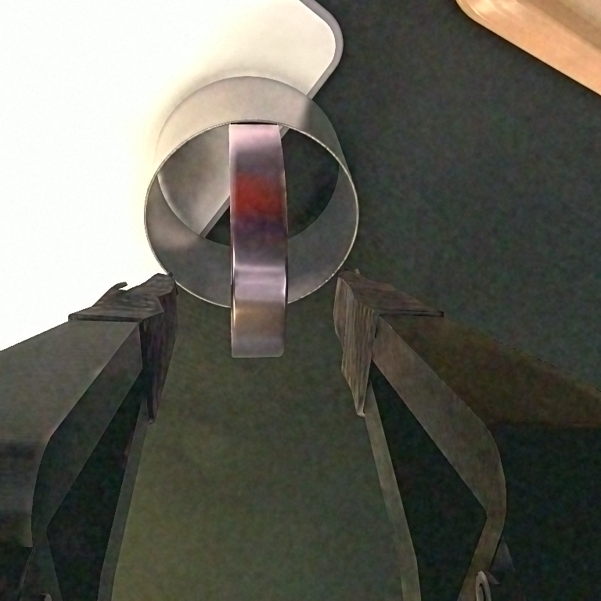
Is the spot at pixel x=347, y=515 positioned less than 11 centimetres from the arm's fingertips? no
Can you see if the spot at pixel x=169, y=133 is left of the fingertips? yes
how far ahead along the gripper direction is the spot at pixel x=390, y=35 7.3 centimetres
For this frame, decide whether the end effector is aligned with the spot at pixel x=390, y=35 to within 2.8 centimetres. no
